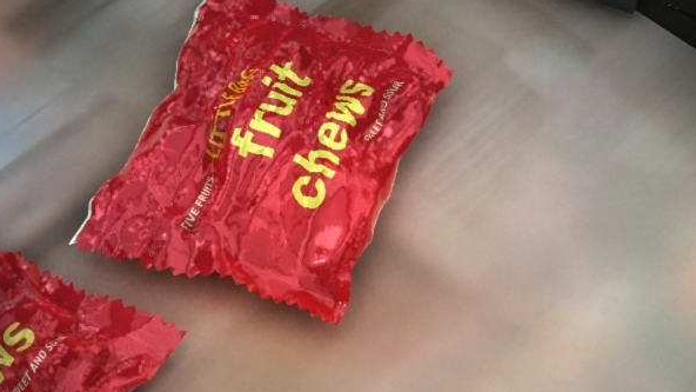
Is the surface at (205, 191) out past 50 in from the camera?
no
Tell me the distance between the surface at (95, 88) and the surface at (688, 1).
5.0 in
What's the spatial distance between the surface at (205, 191) and the surface at (178, 171)?
0.3 in
Say the depth of the surface at (178, 171).
20.4 in
If you stretched a string from the surface at (75, 120) straight to the surface at (694, 292), how long would it be?
5.2 in
What depth does the camera see the surface at (694, 292) at?
20.7 in
